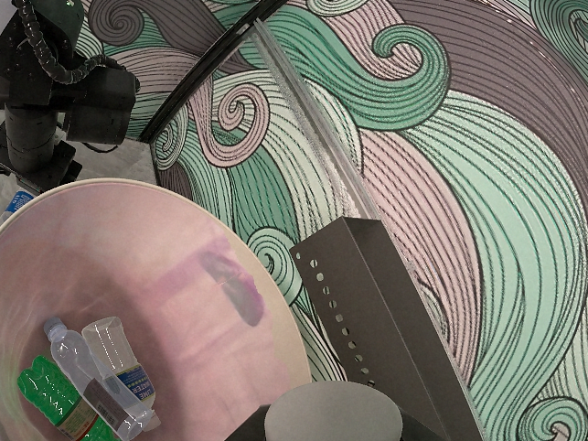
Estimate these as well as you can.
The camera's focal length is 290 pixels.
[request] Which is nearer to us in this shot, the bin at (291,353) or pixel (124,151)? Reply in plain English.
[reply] The bin at (291,353) and pixel (124,151) differ in depth, and the closer of them is the bin at (291,353).
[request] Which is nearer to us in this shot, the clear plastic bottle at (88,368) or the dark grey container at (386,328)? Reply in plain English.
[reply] The clear plastic bottle at (88,368) and the dark grey container at (386,328) differ in depth, and the closer of them is the dark grey container.
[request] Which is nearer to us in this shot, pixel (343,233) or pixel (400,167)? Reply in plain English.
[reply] Pixel (343,233) and pixel (400,167) differ in depth, and the closer of them is pixel (343,233).
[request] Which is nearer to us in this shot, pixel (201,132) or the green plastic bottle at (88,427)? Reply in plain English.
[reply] Pixel (201,132) and the green plastic bottle at (88,427) differ in depth, and the closer of them is the green plastic bottle at (88,427).
